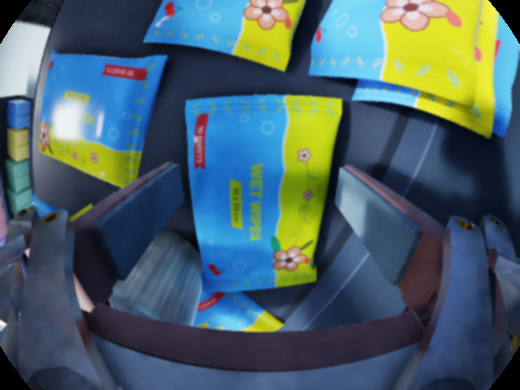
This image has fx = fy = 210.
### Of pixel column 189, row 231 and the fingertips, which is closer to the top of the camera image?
The fingertips

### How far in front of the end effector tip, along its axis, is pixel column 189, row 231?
1.1 centimeters

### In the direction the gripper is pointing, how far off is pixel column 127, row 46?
1.2 centimeters

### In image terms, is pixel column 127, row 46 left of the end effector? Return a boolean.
True

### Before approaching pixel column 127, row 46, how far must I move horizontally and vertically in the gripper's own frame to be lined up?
Left: 8.5 centimeters, up: 8.6 centimeters

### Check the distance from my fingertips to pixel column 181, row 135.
5.3 centimeters

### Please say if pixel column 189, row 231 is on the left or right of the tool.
Left

